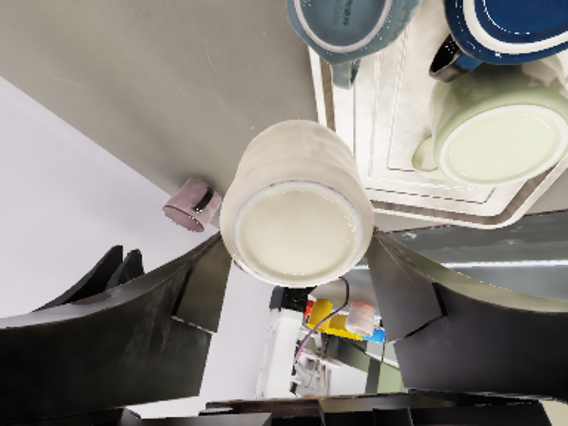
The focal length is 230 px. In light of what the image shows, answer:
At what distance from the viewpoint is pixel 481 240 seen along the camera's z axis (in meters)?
0.33

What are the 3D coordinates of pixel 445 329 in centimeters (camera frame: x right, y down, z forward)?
(5.0, 3.5, 6.4)

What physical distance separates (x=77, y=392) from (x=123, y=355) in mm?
12

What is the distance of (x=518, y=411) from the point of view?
0.178ft

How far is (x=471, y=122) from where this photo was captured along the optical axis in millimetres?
139

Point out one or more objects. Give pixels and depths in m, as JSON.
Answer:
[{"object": "cream mug", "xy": [301, 188], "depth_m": 0.106}, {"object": "purple mug", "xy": [194, 209], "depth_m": 0.461}]

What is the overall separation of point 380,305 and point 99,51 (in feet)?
1.53

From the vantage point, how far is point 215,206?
20.67 inches

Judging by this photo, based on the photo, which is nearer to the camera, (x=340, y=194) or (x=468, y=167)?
(x=340, y=194)

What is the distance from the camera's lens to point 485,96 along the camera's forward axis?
131mm

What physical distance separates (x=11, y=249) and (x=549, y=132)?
80.3 cm

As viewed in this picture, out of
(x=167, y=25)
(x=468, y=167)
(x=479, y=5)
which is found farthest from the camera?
(x=167, y=25)

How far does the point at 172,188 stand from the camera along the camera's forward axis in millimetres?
618

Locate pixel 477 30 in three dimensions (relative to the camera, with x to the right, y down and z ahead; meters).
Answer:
(0.101, -0.094, 0.108)

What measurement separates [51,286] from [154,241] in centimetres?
20.0

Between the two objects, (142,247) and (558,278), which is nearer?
(558,278)

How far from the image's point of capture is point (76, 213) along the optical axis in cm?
58.9

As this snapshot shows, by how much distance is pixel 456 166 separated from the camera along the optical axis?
0.17 metres
